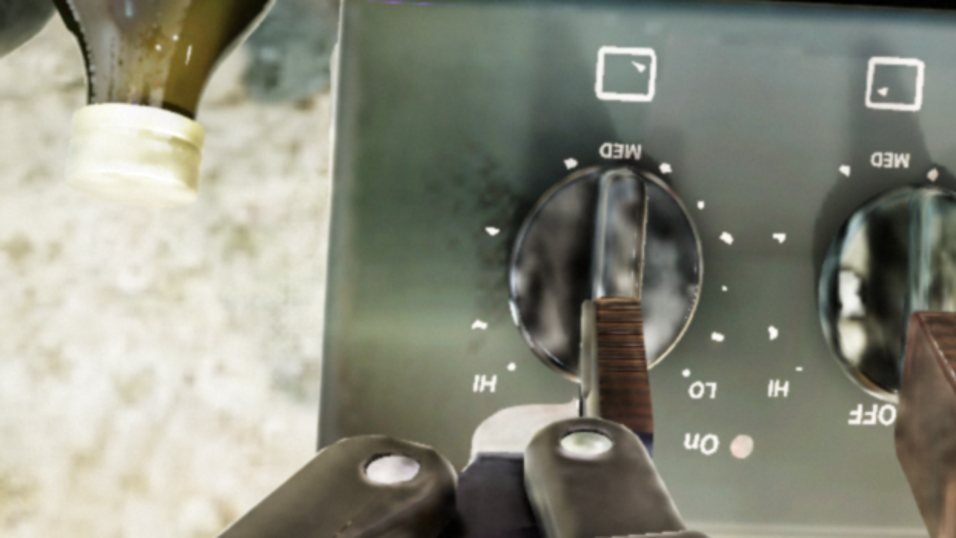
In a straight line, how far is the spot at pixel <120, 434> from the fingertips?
approximately 28.4 cm
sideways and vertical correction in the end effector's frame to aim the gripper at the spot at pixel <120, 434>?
17.1 cm to the left, then 11.8 cm down
